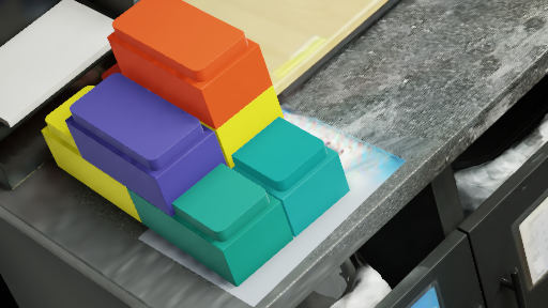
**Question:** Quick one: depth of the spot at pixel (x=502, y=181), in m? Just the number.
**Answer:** 2.14

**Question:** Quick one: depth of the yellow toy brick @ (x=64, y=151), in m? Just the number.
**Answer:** 2.02

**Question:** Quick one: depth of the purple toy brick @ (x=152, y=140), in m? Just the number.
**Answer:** 1.84

